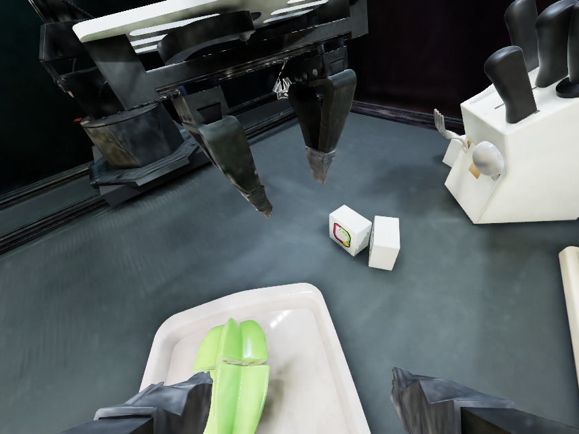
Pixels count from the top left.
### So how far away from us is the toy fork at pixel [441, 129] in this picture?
Depth: 21.8 centimetres.

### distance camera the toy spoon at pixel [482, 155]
Maybe 17.1 centimetres.

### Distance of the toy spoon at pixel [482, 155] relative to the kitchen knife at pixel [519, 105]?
The distance is about 3.7 centimetres.

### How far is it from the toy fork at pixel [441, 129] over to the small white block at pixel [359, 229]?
Around 13.8 centimetres, point to point.

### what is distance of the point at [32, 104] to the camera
Maybe 38.8 centimetres.

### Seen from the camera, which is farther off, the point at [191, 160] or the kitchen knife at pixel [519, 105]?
My answer is the point at [191, 160].

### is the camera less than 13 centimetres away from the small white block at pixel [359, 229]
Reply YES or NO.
NO

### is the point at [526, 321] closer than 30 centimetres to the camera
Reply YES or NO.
YES

